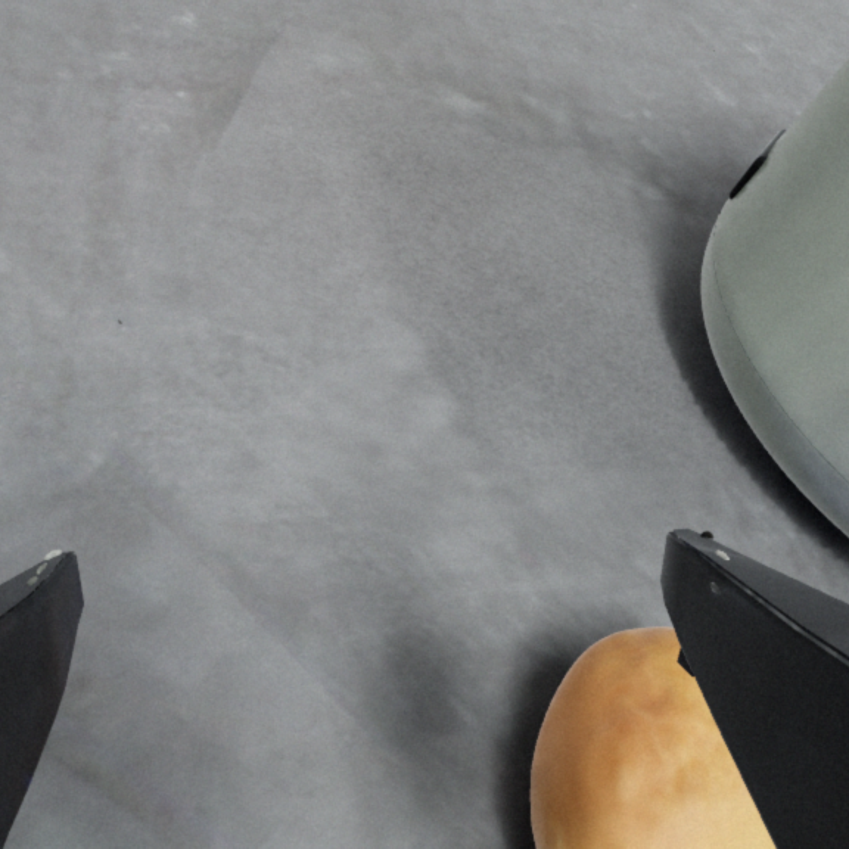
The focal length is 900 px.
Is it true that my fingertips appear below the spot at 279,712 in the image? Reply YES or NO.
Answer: NO
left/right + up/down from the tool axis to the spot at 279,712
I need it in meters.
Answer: 0.022 m to the left; 0.086 m down
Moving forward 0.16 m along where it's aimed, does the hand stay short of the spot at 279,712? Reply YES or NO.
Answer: NO
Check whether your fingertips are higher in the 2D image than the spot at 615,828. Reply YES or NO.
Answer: YES
